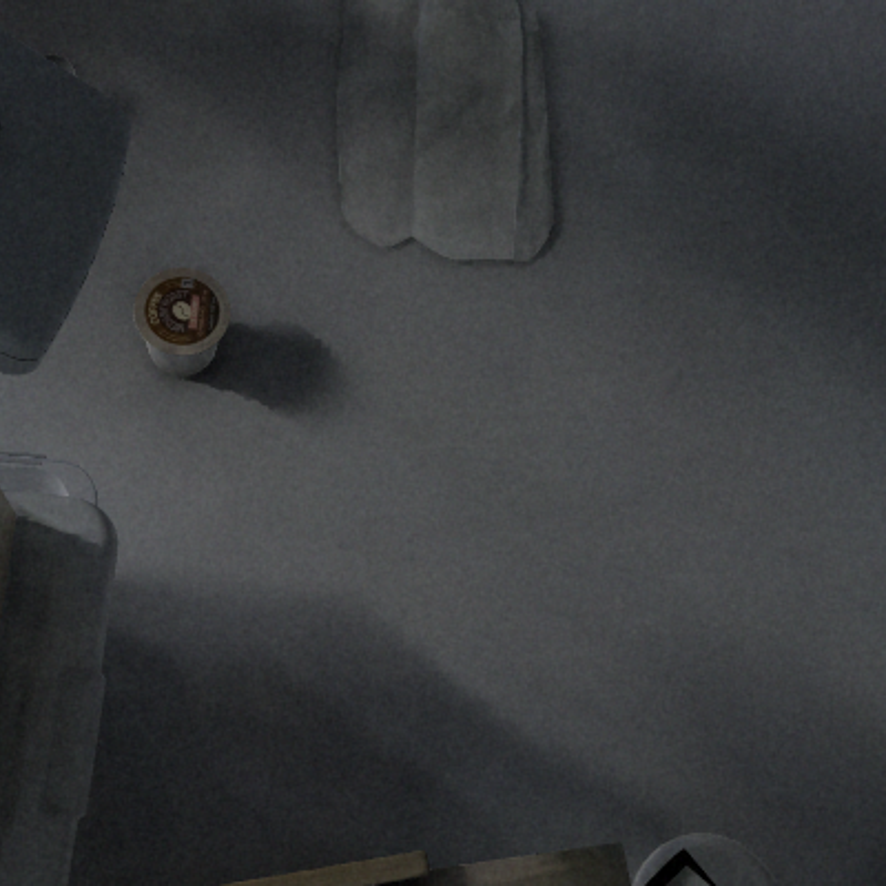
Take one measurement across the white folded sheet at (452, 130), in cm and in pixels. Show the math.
True size ≈ 13.0 cm
Edge pixels: (336, 130), (548, 130)
Size in pixels = 548 − 336 = 212 px
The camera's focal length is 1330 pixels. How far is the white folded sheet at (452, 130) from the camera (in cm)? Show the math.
Distance from the camera = focal length × true size ÷ size in pixels = 1330 × 13.0 ÷ 212 = 81.6 cm
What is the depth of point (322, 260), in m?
0.761
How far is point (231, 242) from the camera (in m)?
0.757
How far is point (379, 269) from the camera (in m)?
0.764
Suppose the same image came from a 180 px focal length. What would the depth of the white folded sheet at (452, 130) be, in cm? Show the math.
Distance from the camera = focal length × true size ÷ size in pixels = 180 × 13.0 ÷ 212 = 11.0 cm
